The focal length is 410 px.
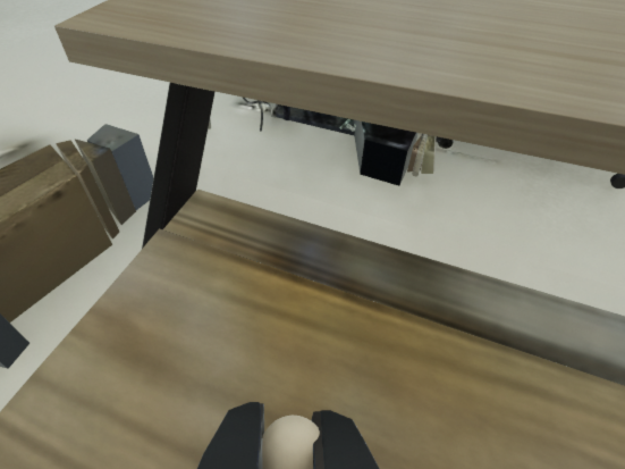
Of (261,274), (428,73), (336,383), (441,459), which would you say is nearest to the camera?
(428,73)

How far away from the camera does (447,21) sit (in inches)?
6.39

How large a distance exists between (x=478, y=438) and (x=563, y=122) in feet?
0.455

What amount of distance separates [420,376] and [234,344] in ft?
0.308

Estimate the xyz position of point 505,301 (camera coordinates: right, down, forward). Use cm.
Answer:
(10.8, 3.7, 23.7)

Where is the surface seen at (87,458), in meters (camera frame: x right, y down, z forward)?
(-0.097, 0.096, 0.175)

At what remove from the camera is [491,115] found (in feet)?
0.408

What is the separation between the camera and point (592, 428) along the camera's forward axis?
7.50 inches

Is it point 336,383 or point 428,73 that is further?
point 336,383

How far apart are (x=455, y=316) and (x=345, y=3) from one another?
167 mm

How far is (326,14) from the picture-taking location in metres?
0.166

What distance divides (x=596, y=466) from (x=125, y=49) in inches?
10.07

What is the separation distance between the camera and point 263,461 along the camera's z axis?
4.58 inches

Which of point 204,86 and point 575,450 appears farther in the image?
point 575,450

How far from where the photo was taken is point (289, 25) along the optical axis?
0.158m

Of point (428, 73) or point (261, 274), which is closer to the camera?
point (428, 73)

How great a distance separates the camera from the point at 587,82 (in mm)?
130

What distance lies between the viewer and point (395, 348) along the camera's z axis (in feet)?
0.700

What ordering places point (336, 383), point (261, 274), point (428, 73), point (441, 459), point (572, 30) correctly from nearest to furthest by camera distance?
point (428, 73) → point (572, 30) → point (441, 459) → point (336, 383) → point (261, 274)

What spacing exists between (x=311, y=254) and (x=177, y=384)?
0.346 ft

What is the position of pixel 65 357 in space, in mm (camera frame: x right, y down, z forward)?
(-126, 62, 205)

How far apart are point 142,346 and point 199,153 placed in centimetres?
13.6

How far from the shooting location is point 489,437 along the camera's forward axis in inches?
7.34
